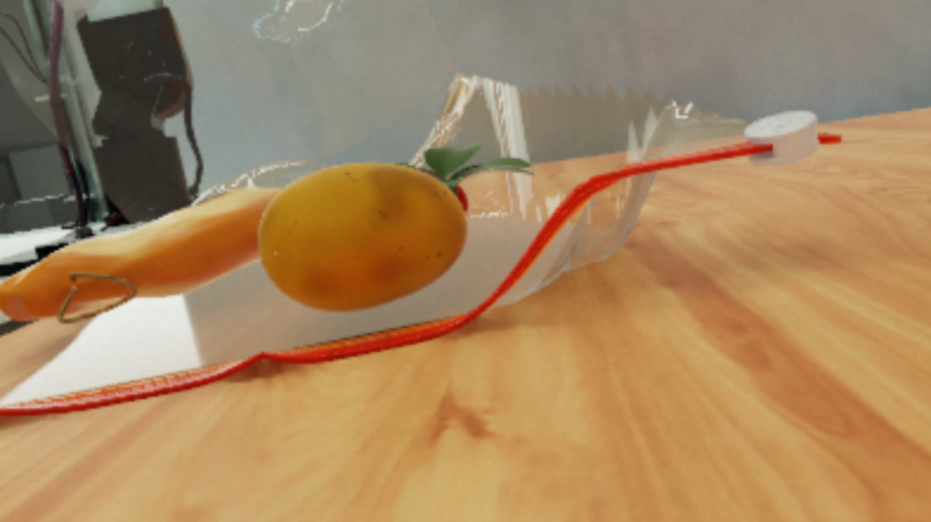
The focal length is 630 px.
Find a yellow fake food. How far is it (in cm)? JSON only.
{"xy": [417, 220], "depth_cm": 18.9}
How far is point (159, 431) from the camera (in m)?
0.14
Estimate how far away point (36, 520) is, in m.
0.11
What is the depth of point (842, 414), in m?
0.11
